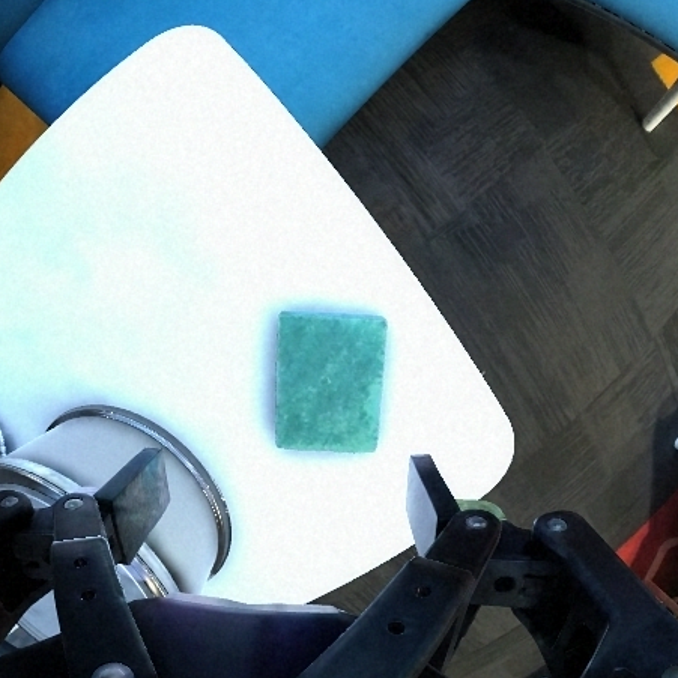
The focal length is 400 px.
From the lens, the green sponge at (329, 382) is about 224 millimeters away.
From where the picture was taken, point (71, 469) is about 168 millimeters away.
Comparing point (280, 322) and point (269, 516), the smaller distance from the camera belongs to point (280, 322).
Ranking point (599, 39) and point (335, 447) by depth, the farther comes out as point (599, 39).
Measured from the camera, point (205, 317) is 235 millimeters away.
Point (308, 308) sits 235 millimeters from the camera.
